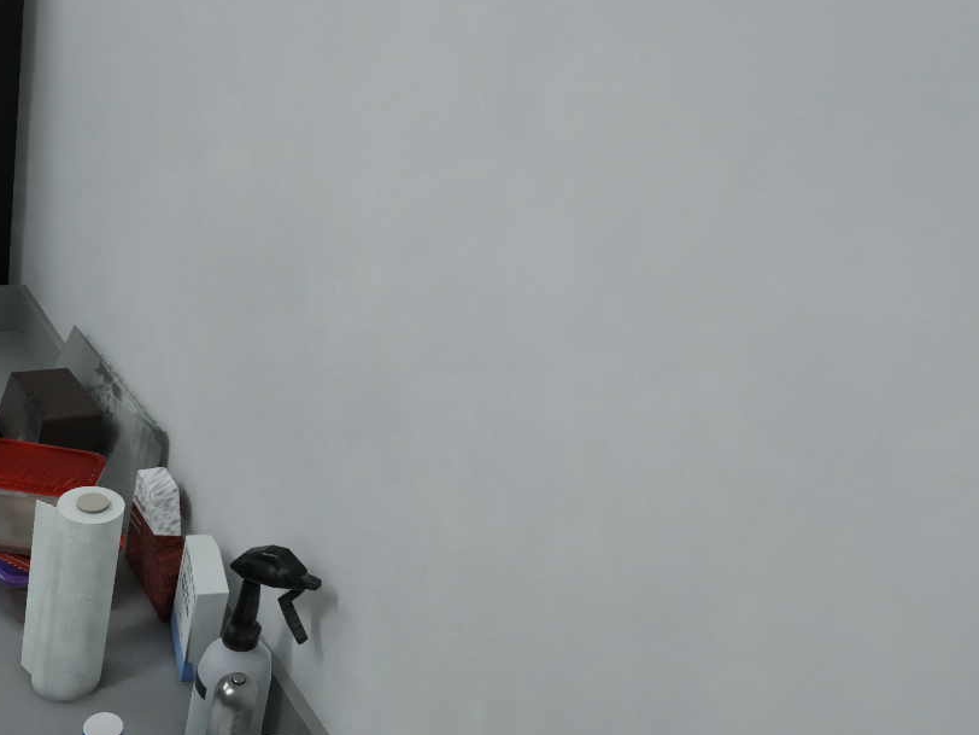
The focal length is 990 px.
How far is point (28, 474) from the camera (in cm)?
130.7
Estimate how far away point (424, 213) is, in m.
0.943
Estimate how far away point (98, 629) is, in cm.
121.5
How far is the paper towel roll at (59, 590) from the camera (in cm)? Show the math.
Real size ≈ 9.9 cm
Edges: (27, 587), (111, 597)
Size in the image = √((111 − 27)² + (597 − 587)²) = 85 px
Distance = focal length × real size / size in the image = 990 × 9.9 / 85 = 115.3 cm
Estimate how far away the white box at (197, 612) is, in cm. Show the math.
Real size ≈ 18.9 cm
Edges: (185, 681), (212, 538)
Size in the image = √((212 − 185)² + (681 − 538)²) = 146 px
Distance = focal length × real size / size in the image = 990 × 18.9 / 146 = 128.2 cm
